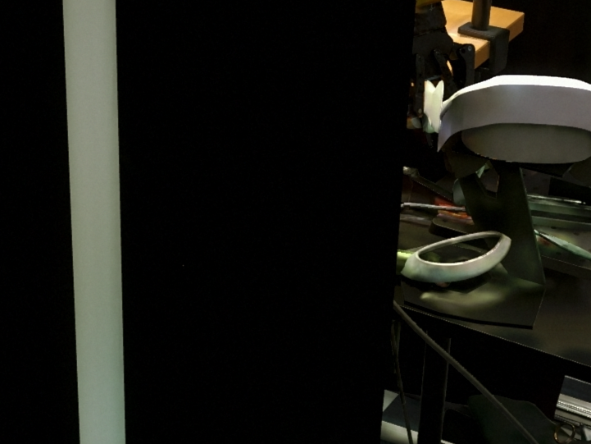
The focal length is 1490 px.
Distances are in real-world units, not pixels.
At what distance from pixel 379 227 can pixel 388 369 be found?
75.9 centimetres

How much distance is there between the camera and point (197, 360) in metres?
1.054

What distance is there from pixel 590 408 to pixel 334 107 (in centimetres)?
183.0

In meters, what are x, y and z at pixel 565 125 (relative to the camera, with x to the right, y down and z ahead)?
(0.251, -0.089, 1.389)

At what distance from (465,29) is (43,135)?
1.132 meters

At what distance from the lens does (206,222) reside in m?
1.001

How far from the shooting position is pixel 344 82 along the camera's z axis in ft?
3.059

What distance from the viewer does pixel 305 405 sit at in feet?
3.442

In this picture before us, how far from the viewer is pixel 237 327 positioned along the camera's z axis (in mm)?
1030

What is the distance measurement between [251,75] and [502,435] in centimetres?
171.2

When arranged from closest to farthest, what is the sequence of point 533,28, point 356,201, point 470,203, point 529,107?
1. point 356,201
2. point 529,107
3. point 470,203
4. point 533,28

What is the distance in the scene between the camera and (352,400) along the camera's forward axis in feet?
3.398

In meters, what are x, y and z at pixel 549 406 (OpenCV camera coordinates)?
(0.446, 0.324, 2.616)

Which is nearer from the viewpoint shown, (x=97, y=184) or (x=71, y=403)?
(x=97, y=184)

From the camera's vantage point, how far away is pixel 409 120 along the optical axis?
5.464 ft

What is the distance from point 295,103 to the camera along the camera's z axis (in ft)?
3.106

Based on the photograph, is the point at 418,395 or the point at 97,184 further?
the point at 418,395

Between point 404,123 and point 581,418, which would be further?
point 581,418

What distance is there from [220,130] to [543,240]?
2.129 ft

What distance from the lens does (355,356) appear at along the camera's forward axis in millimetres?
1019

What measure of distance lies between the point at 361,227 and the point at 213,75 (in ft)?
0.452

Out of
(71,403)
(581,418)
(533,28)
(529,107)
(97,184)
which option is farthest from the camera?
(581,418)

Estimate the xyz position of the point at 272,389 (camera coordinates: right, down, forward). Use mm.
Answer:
(-16, 117, 1048)
